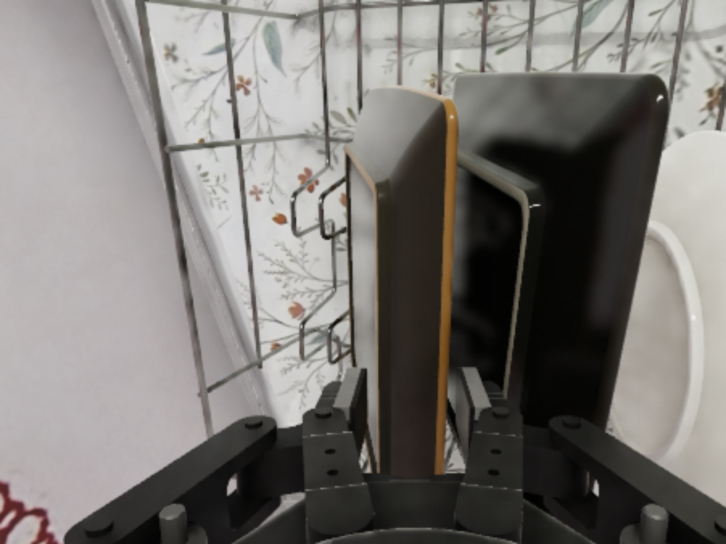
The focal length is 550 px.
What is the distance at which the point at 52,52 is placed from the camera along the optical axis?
43.8 centimetres

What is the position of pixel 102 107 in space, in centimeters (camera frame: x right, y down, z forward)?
(-20.6, -13.1, 46.7)

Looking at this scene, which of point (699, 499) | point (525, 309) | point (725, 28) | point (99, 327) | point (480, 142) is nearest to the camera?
point (699, 499)

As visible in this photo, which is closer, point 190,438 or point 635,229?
point 635,229

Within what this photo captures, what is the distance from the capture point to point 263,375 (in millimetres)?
486

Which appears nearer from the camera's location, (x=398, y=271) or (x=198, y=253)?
(x=398, y=271)

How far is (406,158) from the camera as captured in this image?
0.177 metres

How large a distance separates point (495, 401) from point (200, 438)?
1.240ft

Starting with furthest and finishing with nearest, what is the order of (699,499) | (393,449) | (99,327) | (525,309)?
(99,327) → (393,449) → (525,309) → (699,499)

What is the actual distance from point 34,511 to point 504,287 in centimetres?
33.5

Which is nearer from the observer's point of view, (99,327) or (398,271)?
(398,271)

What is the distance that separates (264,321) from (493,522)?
0.384 metres

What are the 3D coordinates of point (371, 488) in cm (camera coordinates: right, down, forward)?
(0.2, 4.8, 11.8)

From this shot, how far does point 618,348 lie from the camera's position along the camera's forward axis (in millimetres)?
150

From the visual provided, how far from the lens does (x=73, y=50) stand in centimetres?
45.4

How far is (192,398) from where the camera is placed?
48.6 cm

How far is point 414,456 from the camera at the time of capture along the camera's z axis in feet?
0.664

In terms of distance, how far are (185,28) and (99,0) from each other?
0.258 feet

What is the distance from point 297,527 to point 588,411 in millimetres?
99

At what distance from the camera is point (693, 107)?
0.304m

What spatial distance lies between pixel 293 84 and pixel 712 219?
284mm

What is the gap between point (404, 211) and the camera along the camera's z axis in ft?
0.594

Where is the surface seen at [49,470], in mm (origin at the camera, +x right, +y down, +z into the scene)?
(-203, 130, 370)
